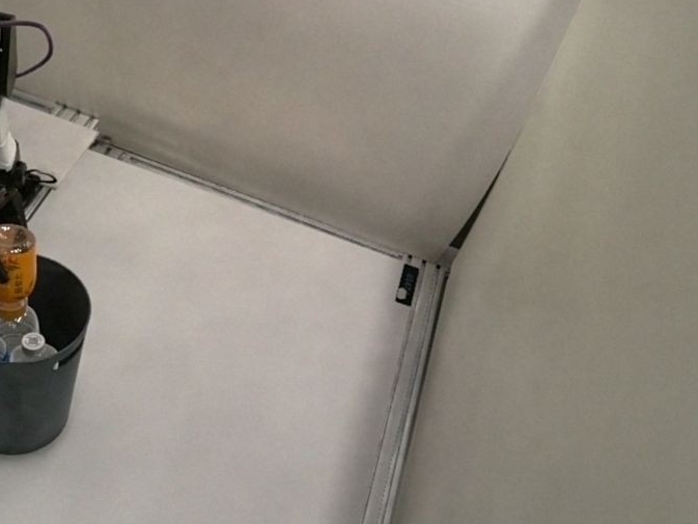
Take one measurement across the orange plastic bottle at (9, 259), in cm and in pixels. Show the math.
Actual size: about 11.6 cm
Endpoints: (9, 224), (9, 313)
Size in the image = 313 - 224 = 89 px
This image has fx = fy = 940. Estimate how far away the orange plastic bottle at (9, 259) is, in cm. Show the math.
Distance from the camera = focal length * actual size / size in the image = 940 * 11.6 / 89 = 122.5 cm
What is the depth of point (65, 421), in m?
1.40
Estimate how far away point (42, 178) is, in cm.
173.1
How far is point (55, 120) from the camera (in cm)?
184.4
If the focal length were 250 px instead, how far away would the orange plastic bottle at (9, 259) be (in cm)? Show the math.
Distance from the camera = focal length * actual size / size in the image = 250 * 11.6 / 89 = 32.6 cm
